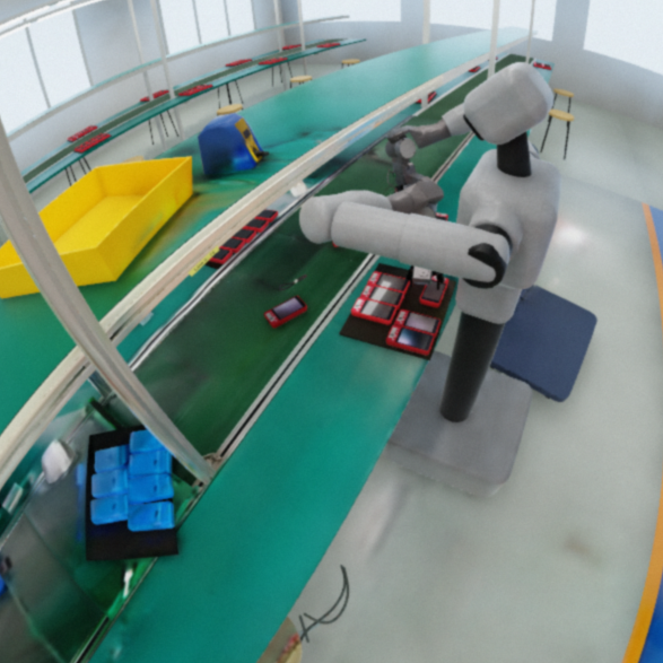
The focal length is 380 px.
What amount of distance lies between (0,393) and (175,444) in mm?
340

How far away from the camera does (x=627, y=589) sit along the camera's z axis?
969mm

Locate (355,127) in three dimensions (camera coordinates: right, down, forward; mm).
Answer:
(52, -524, 881)

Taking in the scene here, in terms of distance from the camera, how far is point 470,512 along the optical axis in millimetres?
1355

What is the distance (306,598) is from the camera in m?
1.213

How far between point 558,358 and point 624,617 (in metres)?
1.259

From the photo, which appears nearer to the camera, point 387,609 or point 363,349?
point 363,349

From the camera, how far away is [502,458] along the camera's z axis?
48.94 inches

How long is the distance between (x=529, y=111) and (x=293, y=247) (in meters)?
0.962

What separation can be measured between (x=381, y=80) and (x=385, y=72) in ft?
0.528

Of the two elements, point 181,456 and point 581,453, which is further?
point 581,453

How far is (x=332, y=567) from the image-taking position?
1286mm

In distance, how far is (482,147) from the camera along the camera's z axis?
183.1 centimetres

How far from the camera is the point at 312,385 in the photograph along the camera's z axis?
0.965 m

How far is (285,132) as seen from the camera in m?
0.855

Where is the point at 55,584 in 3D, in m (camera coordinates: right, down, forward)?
(-0.704, 0.631, 0.632)

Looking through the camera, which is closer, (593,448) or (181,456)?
(181,456)
